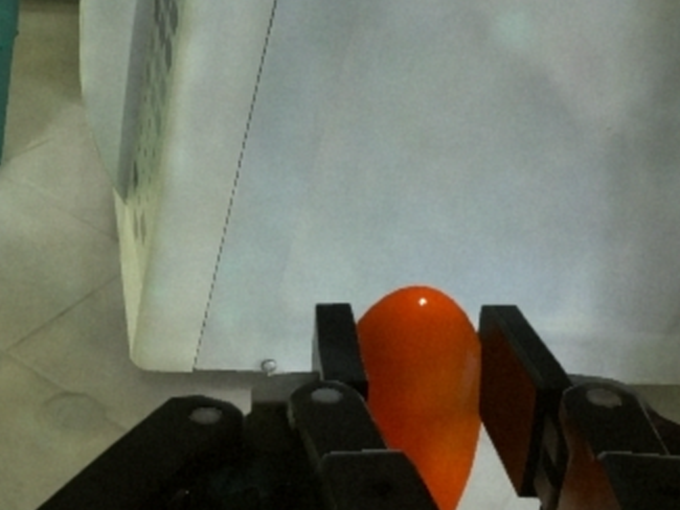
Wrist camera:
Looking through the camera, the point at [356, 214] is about 32 centimeters away.
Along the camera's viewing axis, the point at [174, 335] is 33 centimeters out.
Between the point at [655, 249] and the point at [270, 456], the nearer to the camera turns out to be the point at [270, 456].
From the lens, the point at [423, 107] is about 30 centimeters away.
